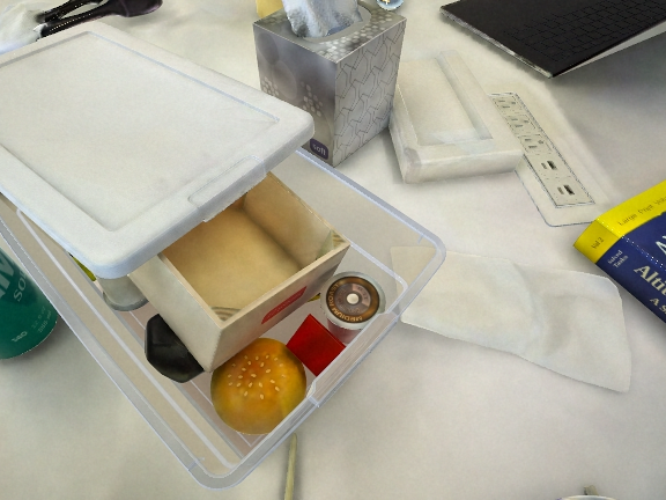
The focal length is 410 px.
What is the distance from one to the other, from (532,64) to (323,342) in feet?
1.680

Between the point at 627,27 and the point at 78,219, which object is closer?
the point at 78,219

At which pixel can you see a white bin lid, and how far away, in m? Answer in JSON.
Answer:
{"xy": [80, 152], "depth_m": 0.296}

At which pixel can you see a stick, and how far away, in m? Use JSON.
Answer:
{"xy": [293, 445], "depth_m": 0.295}

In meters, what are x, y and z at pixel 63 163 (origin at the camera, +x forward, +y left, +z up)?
(0.287, 0.200, 0.064)

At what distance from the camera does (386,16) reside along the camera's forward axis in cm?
41.6

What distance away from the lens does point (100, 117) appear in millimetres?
326

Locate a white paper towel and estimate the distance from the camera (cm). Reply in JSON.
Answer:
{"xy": [552, 320], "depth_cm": 36.5}

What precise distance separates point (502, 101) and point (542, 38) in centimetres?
15.8

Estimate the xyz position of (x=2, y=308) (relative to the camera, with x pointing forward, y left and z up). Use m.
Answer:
(0.282, 0.243, -0.043)

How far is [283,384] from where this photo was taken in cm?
30.3

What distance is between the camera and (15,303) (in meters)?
0.292

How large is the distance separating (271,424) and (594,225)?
1.082 ft

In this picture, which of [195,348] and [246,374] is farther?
[246,374]

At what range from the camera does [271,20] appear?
41.1 cm

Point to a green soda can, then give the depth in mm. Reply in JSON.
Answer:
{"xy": [0, 315], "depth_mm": 282}

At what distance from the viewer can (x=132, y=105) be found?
0.338 meters

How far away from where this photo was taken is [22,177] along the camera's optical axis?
272 millimetres

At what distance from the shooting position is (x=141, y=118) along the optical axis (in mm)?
326

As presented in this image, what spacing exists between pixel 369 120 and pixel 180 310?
31.5 centimetres

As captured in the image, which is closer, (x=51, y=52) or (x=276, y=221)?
(x=276, y=221)
